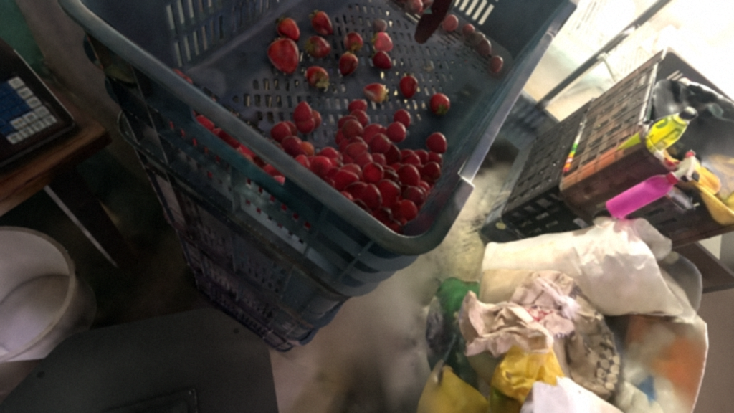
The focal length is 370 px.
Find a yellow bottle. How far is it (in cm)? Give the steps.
Pixel: (671, 126)
Edges: (645, 126), (662, 150)
Apparent span = sqrt((662 - 645)^2 + (150 - 126)^2) = 29 px
Actual span ≈ 7.7 cm
Distance = focal length * actual span / apparent span = 370 * 7.7 / 29 = 98.2 cm
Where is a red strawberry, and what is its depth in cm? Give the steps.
Pixel: (289, 25)
Edges: (277, 18), (298, 40)
Apparent span = sqrt((298 - 277)^2 + (40 - 18)^2) = 30 px
Actual span ≈ 4.4 cm
Distance = focal length * actual span / apparent span = 370 * 4.4 / 30 = 54.3 cm
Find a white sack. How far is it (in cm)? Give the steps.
Pixel: (636, 269)
Edges: (587, 296), (609, 212)
Apparent span = sqrt((609 - 587)^2 + (296 - 212)^2) = 87 px
Actual span ≈ 25.4 cm
Distance = focal length * actual span / apparent span = 370 * 25.4 / 87 = 108.0 cm
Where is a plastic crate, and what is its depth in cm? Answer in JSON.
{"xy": [282, 324], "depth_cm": 86.7}
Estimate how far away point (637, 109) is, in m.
1.16
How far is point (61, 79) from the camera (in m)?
1.18
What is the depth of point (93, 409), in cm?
76.7
